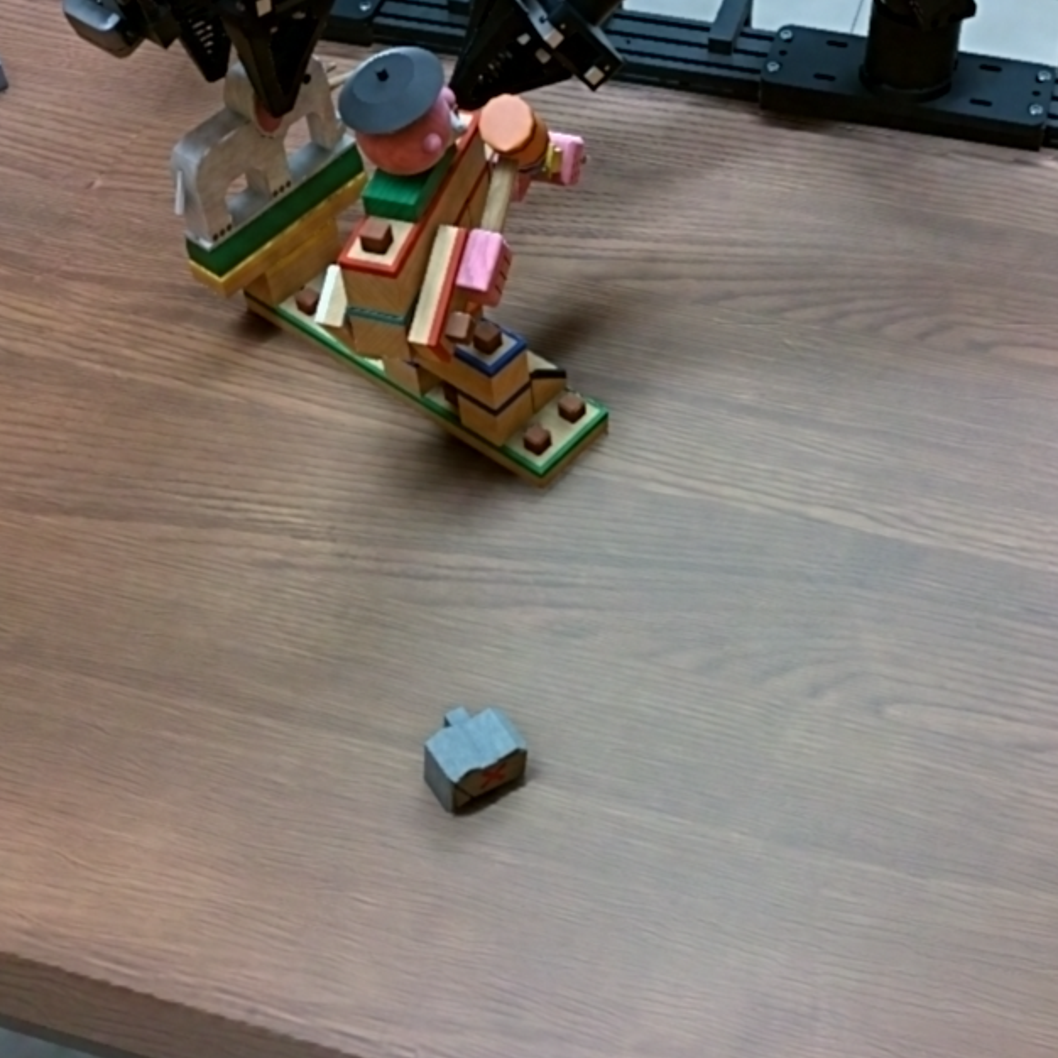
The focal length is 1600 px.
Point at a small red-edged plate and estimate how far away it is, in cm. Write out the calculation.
Pixel: (441, 301)
Edge pixels: (434, 360), (468, 235)
Size in the image = √((468 - 434)² + (360 - 235)²) = 130 px
Actual size ≈ 6.7 cm
Distance = focal length × actual size / size in the image = 1600 × 6.7 / 130 = 82.5 cm
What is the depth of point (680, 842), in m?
0.814
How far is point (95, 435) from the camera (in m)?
0.991
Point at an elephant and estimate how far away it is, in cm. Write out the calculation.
Pixel: (201, 176)
Edge pixels: (175, 210), (331, 94)
Size in the image = √((331 - 175)² + (210 - 94)²) = 194 px
Actual size ≈ 12.2 cm
Distance = focal length × actual size / size in the image = 1600 × 12.2 / 194 = 100.6 cm
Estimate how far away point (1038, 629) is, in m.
0.882
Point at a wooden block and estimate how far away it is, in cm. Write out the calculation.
Pixel: (289, 281)
Edge pixels: (258, 298), (339, 237)
Size in the image = √((339 - 258)² + (298 - 237)²) = 101 px
Actual size ≈ 6.6 cm
Distance = focal length × actual size / size in the image = 1600 × 6.6 / 101 = 104.6 cm
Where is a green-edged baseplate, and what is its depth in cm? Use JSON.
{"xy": [551, 448], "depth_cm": 95.0}
